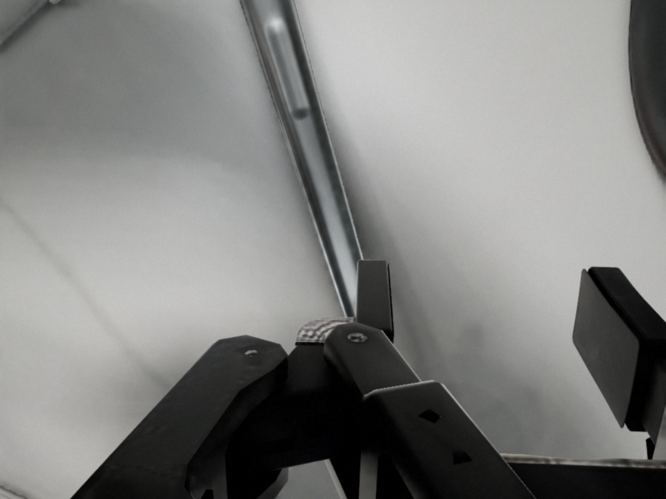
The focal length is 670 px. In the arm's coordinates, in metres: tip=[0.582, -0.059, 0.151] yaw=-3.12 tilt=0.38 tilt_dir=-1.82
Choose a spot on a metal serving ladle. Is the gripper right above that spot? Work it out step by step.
Metal serving ladle: pixel (325, 184)
Where the gripper would land: (395, 268)
Offset right in the image ≈ -0.032 m
Offset up in the image ≈ 0.034 m
Image right, in the arm's axes = (cos(yaw), sin(yaw)) = (cos(-3.12), sin(-3.12)) = (-1.000, -0.022)
Image up, in the arm's axes = (-sin(yaw), cos(yaw)) = (0.022, -1.000)
Move = offset right · image right + offset up · image up = -0.032 · (-1.000, -0.022) + 0.034 · (0.022, -1.000) = (0.033, -0.033) m
New position = tip + move = (0.582, -0.059) + (0.033, -0.033) = (0.615, -0.092) m
Length of the move = √(0.033² + (-0.033)²) = 0.047 m
Lined up (within 0.02 m)? 0.047 ≥ 0.02, so no
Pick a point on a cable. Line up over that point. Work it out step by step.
Cable: pixel (13, 28)
Where the gripper would land: (395, 268)
Offset right in the image ≈ -0.161 m
Offset up in the image ≈ 0.093 m
Image right, in the arm's axes = (cos(yaw), sin(yaw)) = (cos(-3.12), sin(-3.12)) = (-1.000, -0.022)
Image up, in the arm's axes = (-sin(yaw), cos(yaw)) = (0.022, -1.000)
Move = offset right · image right + offset up · image up = -0.161 · (-1.000, -0.022) + 0.093 · (0.022, -1.000) = (0.163, -0.089) m
New position = tip + move = (0.582, -0.059) + (0.163, -0.089) = (0.745, -0.148) m
Length of the move = √(0.163² + (-0.089)²) = 0.186 m
Lined up already (within 0.02 m)? 0.186 ≥ 0.02, so no
